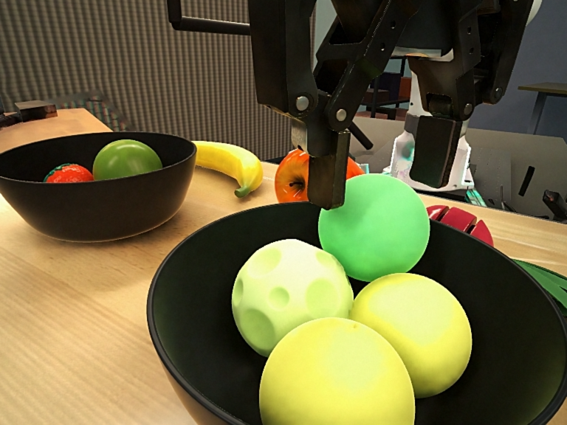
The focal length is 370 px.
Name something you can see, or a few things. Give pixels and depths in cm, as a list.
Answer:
- yellow toy banana (233, 165): 44.9 cm

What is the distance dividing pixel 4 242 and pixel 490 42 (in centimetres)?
38.4

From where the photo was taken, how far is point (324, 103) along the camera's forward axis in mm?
152

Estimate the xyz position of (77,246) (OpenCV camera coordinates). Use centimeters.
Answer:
(-17.5, 2.8, 31.7)

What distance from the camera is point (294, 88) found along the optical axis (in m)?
0.14

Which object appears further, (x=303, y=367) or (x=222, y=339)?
(x=222, y=339)

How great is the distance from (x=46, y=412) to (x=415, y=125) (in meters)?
0.71

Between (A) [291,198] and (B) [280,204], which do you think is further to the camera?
(A) [291,198]

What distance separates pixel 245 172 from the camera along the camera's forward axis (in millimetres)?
426

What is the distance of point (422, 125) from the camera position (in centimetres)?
20.4

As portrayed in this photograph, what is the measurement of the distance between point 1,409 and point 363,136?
1.07m

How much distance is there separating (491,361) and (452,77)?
0.13 metres

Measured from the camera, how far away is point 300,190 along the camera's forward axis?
1.087 feet

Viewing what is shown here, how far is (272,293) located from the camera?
0.17 metres

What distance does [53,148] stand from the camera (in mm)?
385

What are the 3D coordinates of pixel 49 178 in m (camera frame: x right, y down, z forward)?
(-0.218, -0.032, 0.348)

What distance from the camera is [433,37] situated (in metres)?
0.16

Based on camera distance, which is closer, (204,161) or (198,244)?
(198,244)
